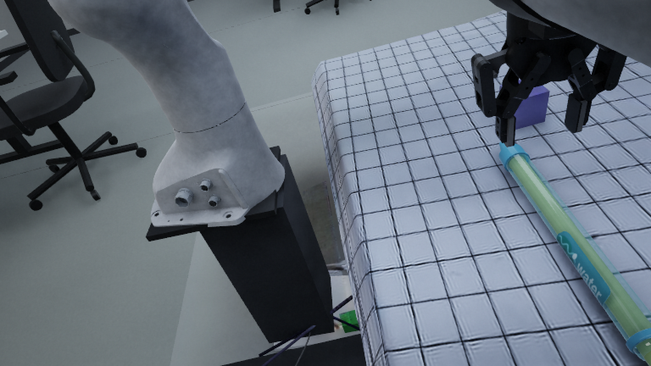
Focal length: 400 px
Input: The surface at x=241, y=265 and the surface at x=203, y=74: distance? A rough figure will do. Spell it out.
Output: thirty-three centimetres
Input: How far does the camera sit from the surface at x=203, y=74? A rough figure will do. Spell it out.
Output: forty-nine centimetres
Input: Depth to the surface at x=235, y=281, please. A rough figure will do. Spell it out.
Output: seventy centimetres
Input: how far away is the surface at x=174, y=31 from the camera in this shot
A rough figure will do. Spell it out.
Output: forty-three centimetres
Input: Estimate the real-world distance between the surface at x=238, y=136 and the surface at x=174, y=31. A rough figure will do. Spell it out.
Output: sixteen centimetres
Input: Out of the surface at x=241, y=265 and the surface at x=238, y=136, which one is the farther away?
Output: the surface at x=241, y=265
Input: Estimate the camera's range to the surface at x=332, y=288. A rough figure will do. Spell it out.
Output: one hundred thirty centimetres
